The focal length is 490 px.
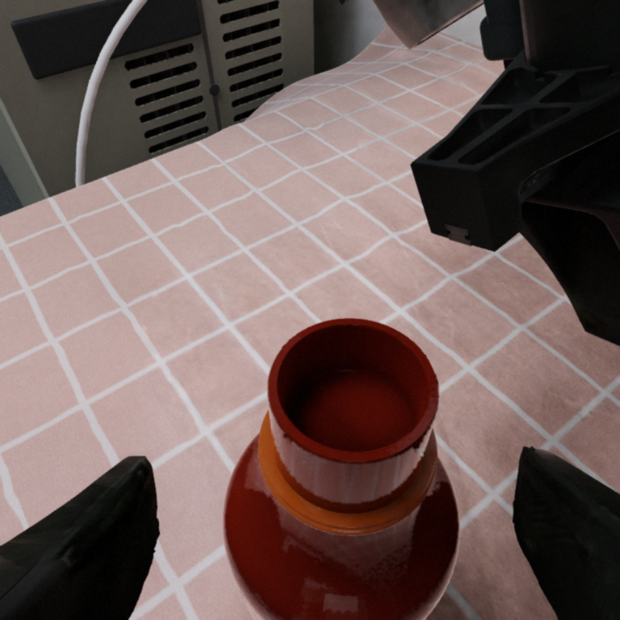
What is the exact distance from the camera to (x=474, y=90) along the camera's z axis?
43.8 cm

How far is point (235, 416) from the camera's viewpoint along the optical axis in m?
0.222

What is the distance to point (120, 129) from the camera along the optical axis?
477 mm

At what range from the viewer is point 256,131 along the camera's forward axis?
15.54 inches

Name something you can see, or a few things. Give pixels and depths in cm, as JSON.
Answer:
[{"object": "red seasoning bottle", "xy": [346, 487], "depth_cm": 6.6}]

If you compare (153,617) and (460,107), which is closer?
(153,617)

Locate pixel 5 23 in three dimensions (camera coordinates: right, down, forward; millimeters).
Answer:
(-234, -220, 373)

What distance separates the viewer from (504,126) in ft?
0.335

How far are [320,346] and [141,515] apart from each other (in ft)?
0.186

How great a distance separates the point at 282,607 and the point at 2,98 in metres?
0.460

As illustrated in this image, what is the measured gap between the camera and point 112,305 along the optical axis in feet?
0.883

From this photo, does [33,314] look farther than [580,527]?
Yes

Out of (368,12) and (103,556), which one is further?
(368,12)

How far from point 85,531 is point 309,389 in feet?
0.143

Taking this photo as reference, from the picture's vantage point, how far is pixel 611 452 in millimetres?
208

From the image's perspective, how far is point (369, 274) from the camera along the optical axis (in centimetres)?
28.2

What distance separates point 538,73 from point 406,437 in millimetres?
103

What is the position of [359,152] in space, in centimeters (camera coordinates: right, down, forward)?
(3.8, -12.0, 37.3)
